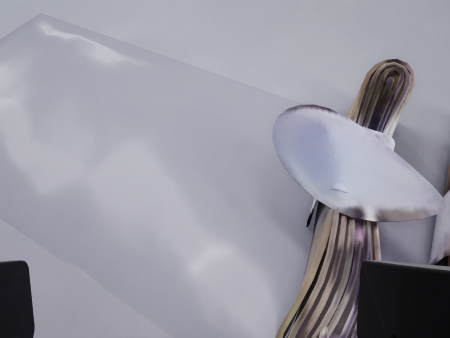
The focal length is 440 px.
the point at (410,83) vertical displacement from fingertip boresight, wrist camera:
up 3 centimetres
gripper tip distance to the wrapped strap at pixel (360,190):
15 centimetres
gripper lateral delta to the point at (410,83):
right 11 centimetres
the point at (385,182) L/R of the gripper:
right
gripper tip distance to the point at (437,206):
16 centimetres
fingertip plane to the point at (385,182):
13 centimetres
